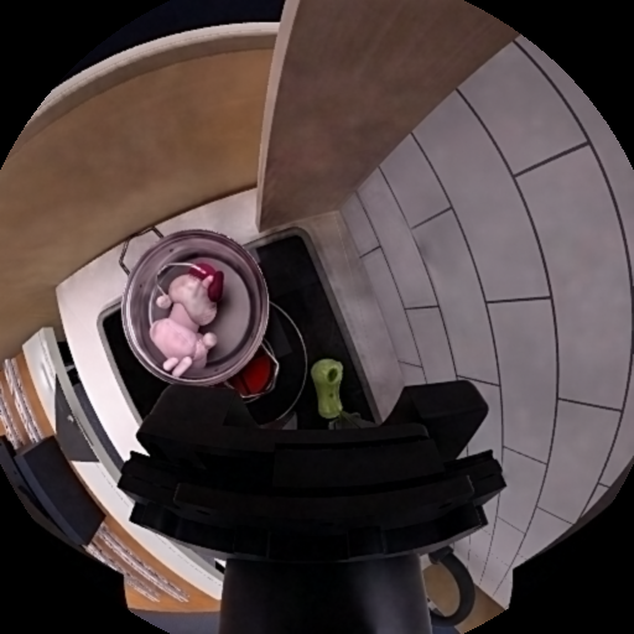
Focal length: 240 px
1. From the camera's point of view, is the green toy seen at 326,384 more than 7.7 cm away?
Yep
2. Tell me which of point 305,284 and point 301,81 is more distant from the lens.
point 305,284
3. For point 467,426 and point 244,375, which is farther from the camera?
point 244,375
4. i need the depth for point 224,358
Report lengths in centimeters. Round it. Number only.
16
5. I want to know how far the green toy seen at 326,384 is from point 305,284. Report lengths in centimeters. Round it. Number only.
7
